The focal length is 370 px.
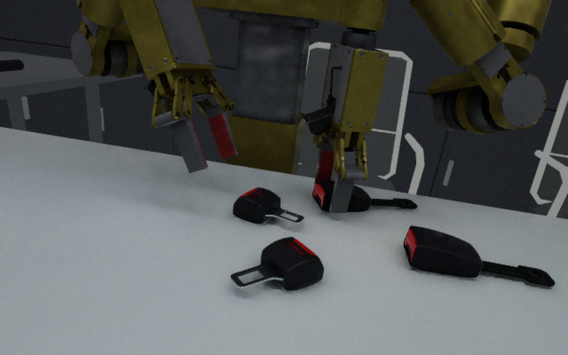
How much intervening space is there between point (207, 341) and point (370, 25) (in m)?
0.358

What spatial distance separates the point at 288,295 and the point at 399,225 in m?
0.224

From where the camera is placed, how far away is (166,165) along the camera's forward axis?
61.2 cm

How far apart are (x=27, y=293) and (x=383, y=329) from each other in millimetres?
302

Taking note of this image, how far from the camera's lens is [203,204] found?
493 millimetres

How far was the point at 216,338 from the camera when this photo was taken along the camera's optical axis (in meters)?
0.283

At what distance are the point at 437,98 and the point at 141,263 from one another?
508 mm

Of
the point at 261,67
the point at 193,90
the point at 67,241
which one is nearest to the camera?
the point at 67,241

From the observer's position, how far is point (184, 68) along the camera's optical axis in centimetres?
41.0

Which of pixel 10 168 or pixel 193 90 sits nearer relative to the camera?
pixel 193 90

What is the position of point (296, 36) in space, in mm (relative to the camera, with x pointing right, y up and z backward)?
(23, 252, -655)

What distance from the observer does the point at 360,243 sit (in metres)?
0.442

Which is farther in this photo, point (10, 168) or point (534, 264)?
point (10, 168)

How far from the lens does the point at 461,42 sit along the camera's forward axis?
44.1cm

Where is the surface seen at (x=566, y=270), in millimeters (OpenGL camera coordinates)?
(338, -111, -437)

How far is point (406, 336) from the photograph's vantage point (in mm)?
307

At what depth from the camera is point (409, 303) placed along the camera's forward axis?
0.347m
